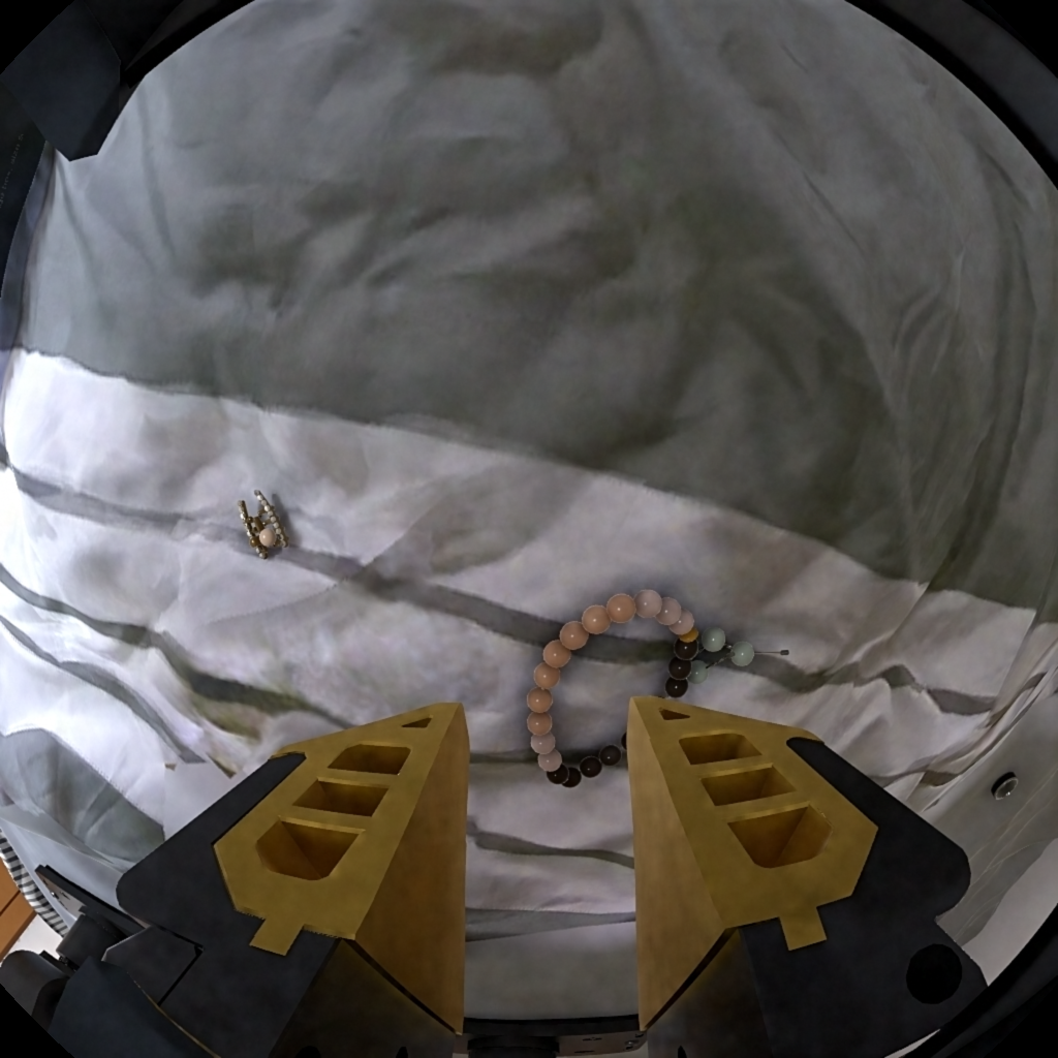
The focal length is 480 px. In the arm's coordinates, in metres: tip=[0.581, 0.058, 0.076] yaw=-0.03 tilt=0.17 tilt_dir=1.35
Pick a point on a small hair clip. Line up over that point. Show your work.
Small hair clip: at (267, 540)
Where the gripper would land: (540, 606)
Offset right in the picture ≈ -0.087 m
Offset up in the picture ≈ 0.025 m
Picture right, in the arm's axes = (cos(yaw), sin(yaw)) = (cos(-0.03), sin(-0.03)) = (1.000, -0.030)
Picture up, in the arm's axes = (-sin(yaw), cos(yaw)) = (0.030, 1.000)
Move = offset right · picture right + offset up · picture up = -0.087 · (1.000, -0.030) + 0.025 · (0.030, 1.000) = (-0.086, 0.028) m
Target = tip + move = (0.581, 0.058) + (-0.086, 0.028) = (0.495, 0.086) m
Length of the move = √((-0.086)² + 0.028²) = 0.090 m
Lined up before the move (within 0.02 m)? 0.090 ≥ 0.02, so no
